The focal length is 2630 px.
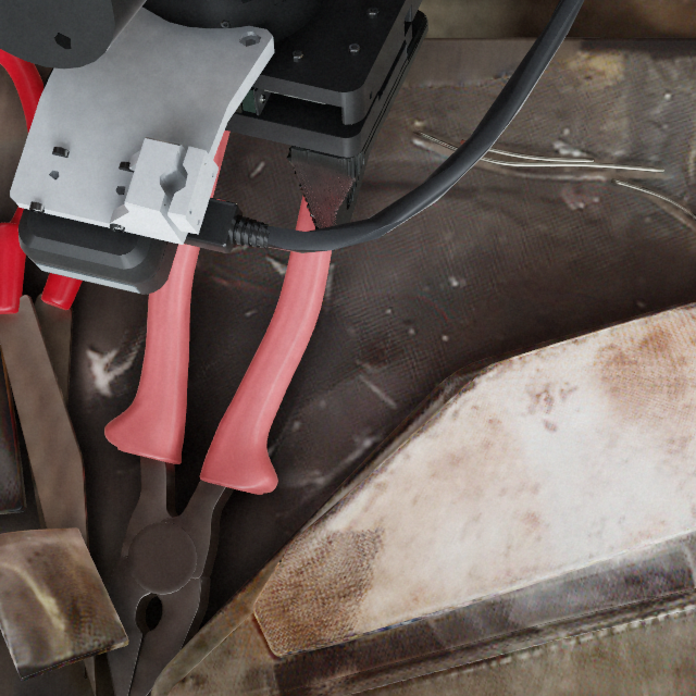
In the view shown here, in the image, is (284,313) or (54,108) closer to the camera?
(54,108)

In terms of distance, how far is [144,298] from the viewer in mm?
872

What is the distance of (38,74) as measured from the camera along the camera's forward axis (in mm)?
891

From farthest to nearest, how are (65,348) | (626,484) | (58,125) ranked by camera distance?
1. (65,348)
2. (626,484)
3. (58,125)

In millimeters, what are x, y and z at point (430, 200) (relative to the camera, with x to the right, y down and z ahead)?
(22, -40, 717)

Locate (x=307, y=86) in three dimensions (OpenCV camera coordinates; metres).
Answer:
(-0.011, -0.074, 0.739)

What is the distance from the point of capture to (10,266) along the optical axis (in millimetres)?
870

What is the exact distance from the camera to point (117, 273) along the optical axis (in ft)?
2.389

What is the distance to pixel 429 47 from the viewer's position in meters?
0.875

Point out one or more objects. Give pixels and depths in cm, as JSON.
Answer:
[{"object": "flat scrap", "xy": [51, 617], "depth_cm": 80.2}, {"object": "pink handled pliers", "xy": [173, 559], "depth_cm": 82.9}]

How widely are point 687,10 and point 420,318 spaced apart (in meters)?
0.167

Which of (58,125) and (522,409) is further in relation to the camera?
(522,409)

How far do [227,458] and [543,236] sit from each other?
0.413 ft

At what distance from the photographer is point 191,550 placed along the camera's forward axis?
0.828 meters

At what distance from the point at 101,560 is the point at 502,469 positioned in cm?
13.8

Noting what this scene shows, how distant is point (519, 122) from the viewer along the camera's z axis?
862mm

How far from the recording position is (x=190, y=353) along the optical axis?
0.864 meters

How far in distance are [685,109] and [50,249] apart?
0.233 m
